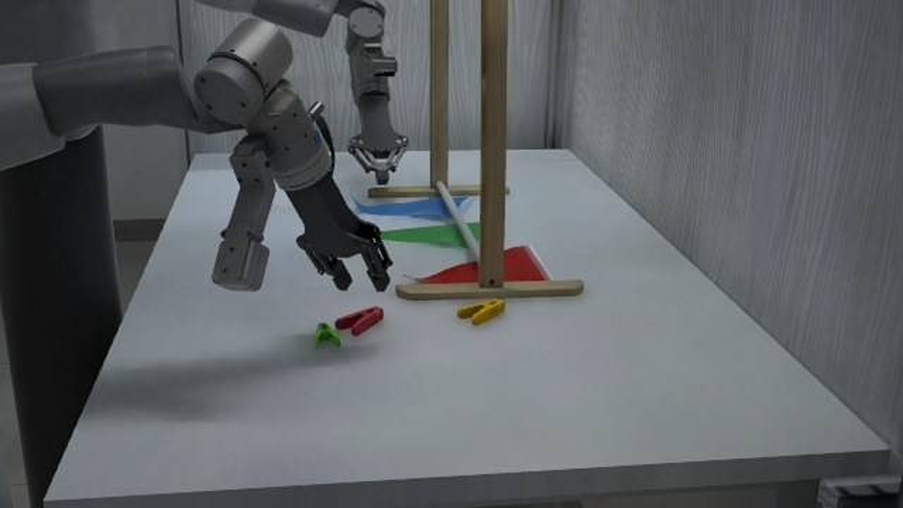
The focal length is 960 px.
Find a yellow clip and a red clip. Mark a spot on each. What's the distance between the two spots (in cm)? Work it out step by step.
Yellow clip: pixel (479, 318), depth ≈ 105.2 cm
Red clip: pixel (361, 316), depth ≈ 104.2 cm
Difference in the image plane ≈ 12.7 cm
Depth difference = 105.2 - 104.2 = 1.0 cm
Distance = √(difference in the image plane² + depth difference²) = √(12.7² + 1.0²) = 12.7 cm
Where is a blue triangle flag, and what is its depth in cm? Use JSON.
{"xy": [395, 210], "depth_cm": 144.3}
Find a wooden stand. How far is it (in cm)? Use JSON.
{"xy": [494, 138], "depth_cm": 107.7}
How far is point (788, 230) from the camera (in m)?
1.019
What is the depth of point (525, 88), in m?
1.863
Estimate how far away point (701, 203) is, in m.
1.236
